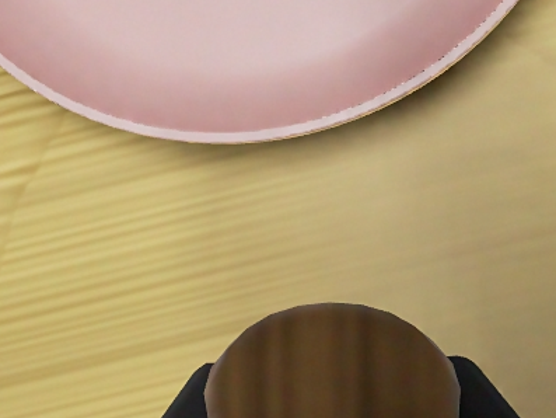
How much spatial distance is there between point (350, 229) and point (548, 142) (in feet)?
0.197

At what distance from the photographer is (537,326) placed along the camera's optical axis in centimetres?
38.6

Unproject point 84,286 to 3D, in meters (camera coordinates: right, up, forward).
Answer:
(-0.055, -0.022, 0.409)

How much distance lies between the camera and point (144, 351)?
0.404 metres

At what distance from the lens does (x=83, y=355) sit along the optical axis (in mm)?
407

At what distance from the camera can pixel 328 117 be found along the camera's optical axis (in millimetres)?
368

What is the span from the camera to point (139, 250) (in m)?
0.407

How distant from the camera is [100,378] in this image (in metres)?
0.405

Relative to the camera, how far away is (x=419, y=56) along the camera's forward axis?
388 millimetres

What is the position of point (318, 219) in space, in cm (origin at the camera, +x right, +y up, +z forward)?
(1.1, -0.3, 39.9)

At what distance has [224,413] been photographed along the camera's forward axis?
0.082m

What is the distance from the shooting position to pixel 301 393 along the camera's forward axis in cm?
7.9

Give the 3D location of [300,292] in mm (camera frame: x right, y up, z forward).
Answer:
(6, -23, 398)
